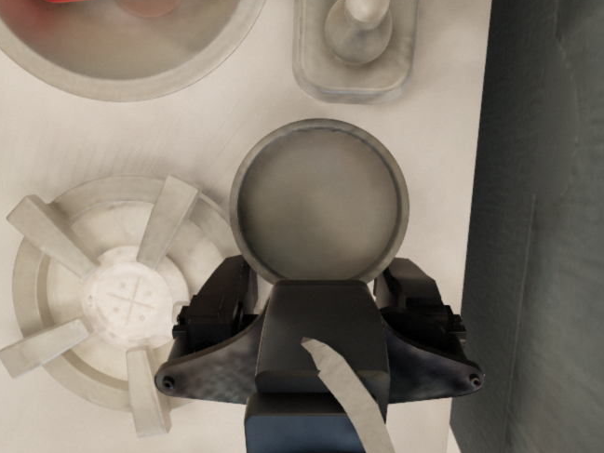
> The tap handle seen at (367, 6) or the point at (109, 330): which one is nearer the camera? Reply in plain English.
It looks like the tap handle seen at (367, 6) is nearer.
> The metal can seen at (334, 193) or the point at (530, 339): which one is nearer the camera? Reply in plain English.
It looks like the metal can seen at (334, 193) is nearer.
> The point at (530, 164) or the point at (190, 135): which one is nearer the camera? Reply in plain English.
It looks like the point at (190, 135) is nearer.
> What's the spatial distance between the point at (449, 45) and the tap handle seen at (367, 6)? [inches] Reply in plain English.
Roughly 3.1 in in a straight line.
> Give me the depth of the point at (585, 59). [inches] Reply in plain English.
It's about 9.9 in away.
